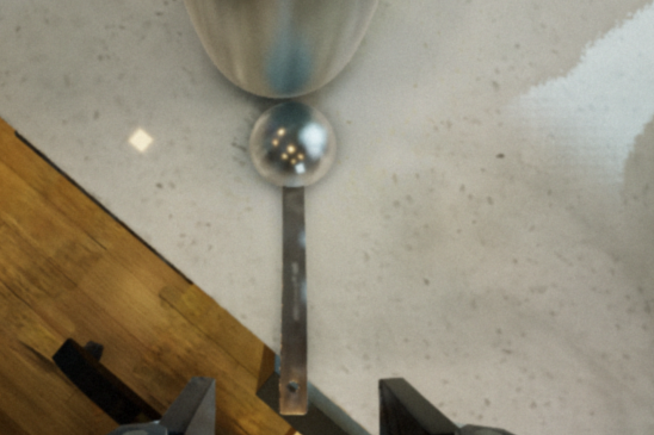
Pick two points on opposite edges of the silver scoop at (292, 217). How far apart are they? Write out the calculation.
Actual span: about 14.5 cm
Opposite edges: (292, 101), (292, 414)
Apparent span = 414 - 101 = 313 px
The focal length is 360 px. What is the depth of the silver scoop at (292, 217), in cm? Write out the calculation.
Depth = focal length * actual span / apparent span = 360 * 14.5 / 313 = 16.7 cm
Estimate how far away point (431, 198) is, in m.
0.18
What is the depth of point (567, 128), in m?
0.18
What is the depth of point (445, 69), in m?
0.19
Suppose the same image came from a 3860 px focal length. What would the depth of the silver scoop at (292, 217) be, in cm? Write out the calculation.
Depth = focal length * actual span / apparent span = 3860 * 14.5 / 313 = 178.8 cm
